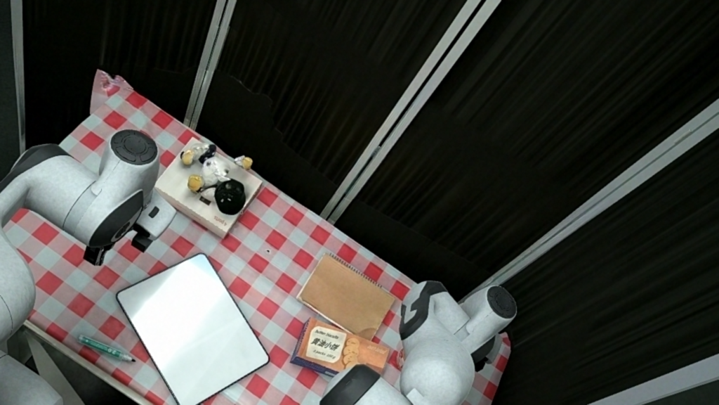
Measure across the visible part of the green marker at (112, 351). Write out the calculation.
Real size ≈ 12.6 cm
Endpoints: (78, 337), (135, 361)
Size in the image = √((135 - 78)² + (361 - 337)²) = 62 px
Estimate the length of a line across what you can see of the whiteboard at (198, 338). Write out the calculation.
Real size ≈ 30.3 cm
Endpoints: (159, 272), (228, 388)
Size in the image = √((228 - 159)² + (388 - 272)²) = 135 px
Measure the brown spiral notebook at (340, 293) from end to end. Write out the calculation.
Real size ≈ 20.8 cm
Endpoints: (310, 274), (382, 320)
Size in the image = √((382 - 310)² + (320 - 274)²) = 85 px
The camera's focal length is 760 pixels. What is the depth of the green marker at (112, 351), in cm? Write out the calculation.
Distance = focal length · real size / size in the image = 760 · 12.6 / 62 = 154.5 cm
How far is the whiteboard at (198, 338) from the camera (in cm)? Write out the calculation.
Distance = focal length · real size / size in the image = 760 · 30.3 / 135 = 170.6 cm
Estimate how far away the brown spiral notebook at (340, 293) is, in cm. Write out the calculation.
Distance = focal length · real size / size in the image = 760 · 20.8 / 85 = 186.0 cm
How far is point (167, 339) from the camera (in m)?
1.64
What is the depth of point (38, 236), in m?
1.65
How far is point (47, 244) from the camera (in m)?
1.65
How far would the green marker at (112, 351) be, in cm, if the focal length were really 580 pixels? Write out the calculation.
Distance = focal length · real size / size in the image = 580 · 12.6 / 62 = 117.9 cm
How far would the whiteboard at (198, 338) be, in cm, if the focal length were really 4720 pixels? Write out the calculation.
Distance = focal length · real size / size in the image = 4720 · 30.3 / 135 = 1059.4 cm
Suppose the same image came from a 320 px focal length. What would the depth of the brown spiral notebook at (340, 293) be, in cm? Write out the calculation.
Distance = focal length · real size / size in the image = 320 · 20.8 / 85 = 78.3 cm
